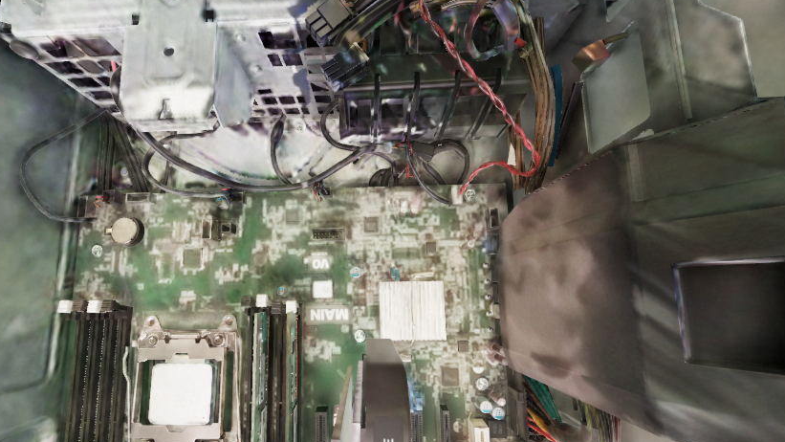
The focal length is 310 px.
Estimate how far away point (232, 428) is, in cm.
21.0
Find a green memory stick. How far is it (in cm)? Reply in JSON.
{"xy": [259, 339], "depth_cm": 19.2}
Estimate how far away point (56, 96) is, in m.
0.220
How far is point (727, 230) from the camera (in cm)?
8.5
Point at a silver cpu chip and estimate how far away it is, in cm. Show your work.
Position in the image: (185, 402)
Endpoints: (180, 431), (186, 353)
Size in pixels = √((186 − 180)² + (431 − 353)²) = 78 px
True size ≈ 5.1 cm
Distance from the camera = focal length × true size / size in pixels = 310 × 5.1 / 78 = 20.3 cm
